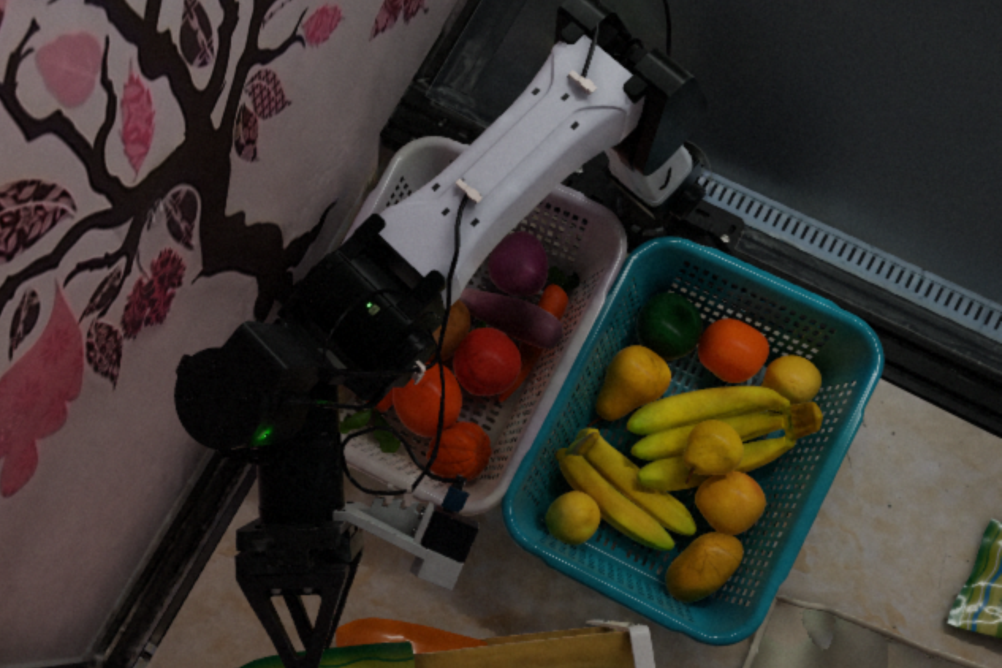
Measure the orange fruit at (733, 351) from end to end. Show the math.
True size ≈ 6.7 cm
Edge pixels: (704, 332), (759, 368)
Size in pixels = sqrt((759 - 704)^2 + (368 - 332)^2) = 66 px
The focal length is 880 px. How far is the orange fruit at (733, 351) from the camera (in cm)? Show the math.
Depth = focal length * true size / size in pixels = 880 * 6.7 / 66 = 89.3 cm
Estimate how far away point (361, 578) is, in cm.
96.5
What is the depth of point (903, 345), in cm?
96.0
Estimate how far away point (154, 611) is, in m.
1.018
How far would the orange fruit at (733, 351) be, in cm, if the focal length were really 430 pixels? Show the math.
Depth = focal length * true size / size in pixels = 430 * 6.7 / 66 = 43.7 cm
